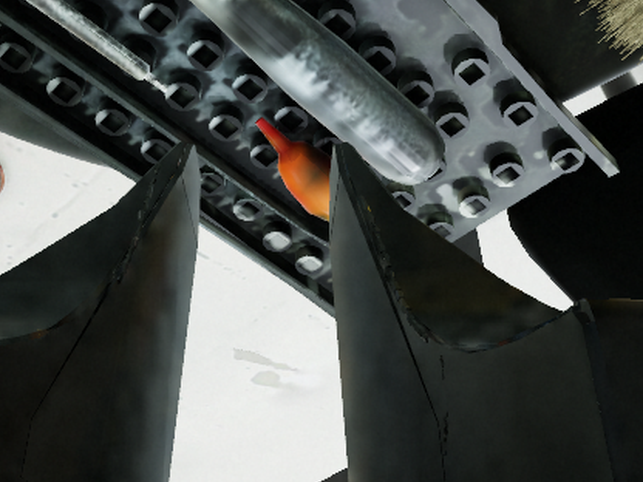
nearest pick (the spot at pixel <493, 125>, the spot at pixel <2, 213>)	the spot at pixel <493, 125>
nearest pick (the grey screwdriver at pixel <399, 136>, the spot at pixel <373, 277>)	the spot at pixel <373, 277>
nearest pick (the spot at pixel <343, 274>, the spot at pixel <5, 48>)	the spot at pixel <343, 274>
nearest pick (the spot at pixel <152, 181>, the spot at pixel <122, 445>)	the spot at pixel <122, 445>
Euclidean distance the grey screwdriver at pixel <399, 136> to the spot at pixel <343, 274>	14.7cm
